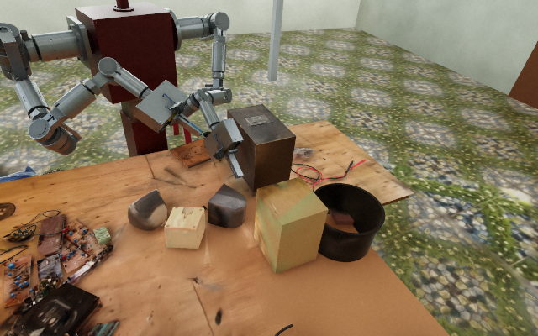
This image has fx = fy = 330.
How wide is the small dark speaker at (141, 210), so I know how far to open the claw? No need to be exact. -> about 13 centimetres
Which one is less deep in the scene, the yellowish box at (284, 243) or the small dark grey speaker at (229, 202)? -> the yellowish box
Confirm or deny: the small dark grey speaker at (229, 202) is wider than 5.9 centimetres. (Y/N) -> Y
Give the depth of the small green block at (104, 233) relative to the camera. No need to be exact. -> about 101 centimetres
